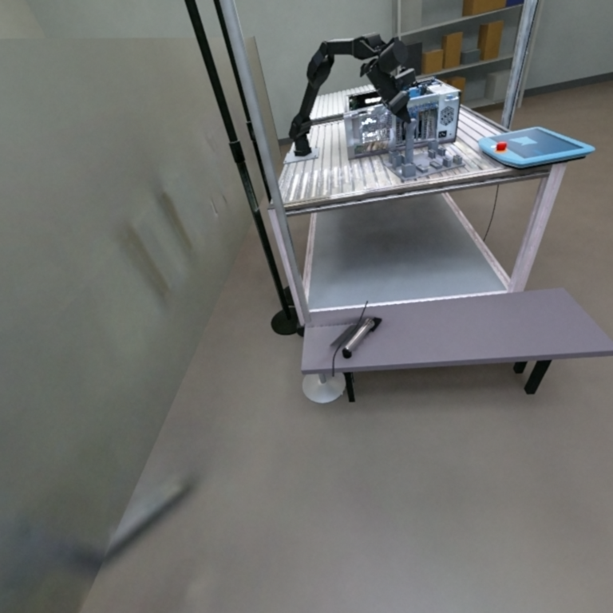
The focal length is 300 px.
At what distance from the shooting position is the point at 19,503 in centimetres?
73.2

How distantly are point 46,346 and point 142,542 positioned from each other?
2.195ft

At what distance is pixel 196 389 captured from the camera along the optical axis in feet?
4.488

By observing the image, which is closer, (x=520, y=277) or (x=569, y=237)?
(x=520, y=277)

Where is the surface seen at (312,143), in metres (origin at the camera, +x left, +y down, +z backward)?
(-0.032, -0.866, -1.616)

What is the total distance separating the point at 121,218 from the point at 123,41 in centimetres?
76.9

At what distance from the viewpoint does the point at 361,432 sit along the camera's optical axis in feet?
3.538

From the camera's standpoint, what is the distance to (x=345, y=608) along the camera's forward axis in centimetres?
75.6

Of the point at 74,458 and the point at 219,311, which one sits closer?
the point at 74,458

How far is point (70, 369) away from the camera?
0.891m

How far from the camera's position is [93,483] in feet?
3.043

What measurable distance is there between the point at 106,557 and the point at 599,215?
2.769m

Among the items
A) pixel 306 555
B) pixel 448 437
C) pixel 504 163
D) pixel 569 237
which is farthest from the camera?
pixel 569 237

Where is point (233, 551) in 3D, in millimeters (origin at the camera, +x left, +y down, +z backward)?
(213, 713, -888)

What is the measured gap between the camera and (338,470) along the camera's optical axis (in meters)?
0.999

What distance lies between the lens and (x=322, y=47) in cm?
102.4

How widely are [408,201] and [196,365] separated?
1655 millimetres
